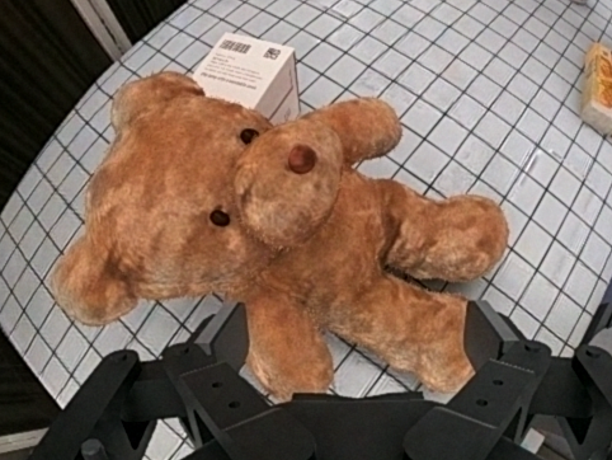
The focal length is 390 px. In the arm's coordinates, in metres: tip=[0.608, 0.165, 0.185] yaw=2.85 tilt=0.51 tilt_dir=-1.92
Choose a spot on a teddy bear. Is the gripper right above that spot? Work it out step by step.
Teddy bear: pixel (300, 235)
Spot straight below the gripper: (348, 336)
Offset right in the image ≈ -0.028 m
Offset up in the image ≈ 0.048 m
Image right, in the arm's axes = (cos(yaw), sin(yaw)) = (cos(2.85), sin(2.85)) = (-0.958, 0.287)
Image up, in the arm's axes = (-sin(yaw), cos(yaw)) = (-0.287, -0.958)
Move = offset right * image right + offset up * image up = -0.028 * (-0.958, 0.287) + 0.048 * (-0.287, -0.958) = (0.013, -0.054) m
Goal = tip + move = (0.608, 0.165) + (0.013, -0.054) = (0.621, 0.111) m
Length of the move = sqrt(0.013^2 + (-0.054)^2) = 0.056 m
Lined up (within 0.02 m)? 0.056 >= 0.02, so no
